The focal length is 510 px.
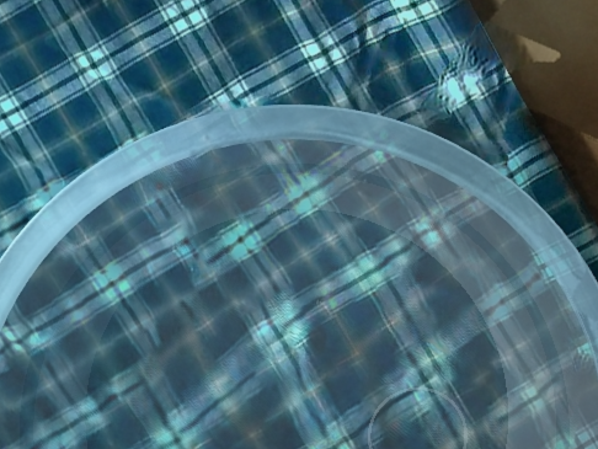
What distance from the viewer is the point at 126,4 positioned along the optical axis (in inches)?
7.73

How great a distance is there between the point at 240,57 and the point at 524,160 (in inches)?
4.58

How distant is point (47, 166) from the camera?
7.92 inches

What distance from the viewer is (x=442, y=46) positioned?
0.630 feet

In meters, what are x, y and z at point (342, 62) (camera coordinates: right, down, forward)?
(0.017, -0.062, 0.194)

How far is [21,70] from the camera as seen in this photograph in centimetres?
19.9

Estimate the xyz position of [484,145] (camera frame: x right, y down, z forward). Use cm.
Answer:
(7.2, -3.0, 19.4)

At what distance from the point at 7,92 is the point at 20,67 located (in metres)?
0.011

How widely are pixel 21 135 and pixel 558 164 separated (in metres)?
0.206

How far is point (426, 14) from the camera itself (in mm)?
192

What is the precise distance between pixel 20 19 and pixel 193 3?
0.066 metres

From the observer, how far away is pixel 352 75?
19.4 centimetres

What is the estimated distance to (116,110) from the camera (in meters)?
0.199

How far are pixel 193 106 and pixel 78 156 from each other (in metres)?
0.048

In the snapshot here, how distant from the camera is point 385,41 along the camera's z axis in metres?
0.193

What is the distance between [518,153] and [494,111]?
19 mm

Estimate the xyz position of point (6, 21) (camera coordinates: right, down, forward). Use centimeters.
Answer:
(-11.0, -7.7, 19.8)

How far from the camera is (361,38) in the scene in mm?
193
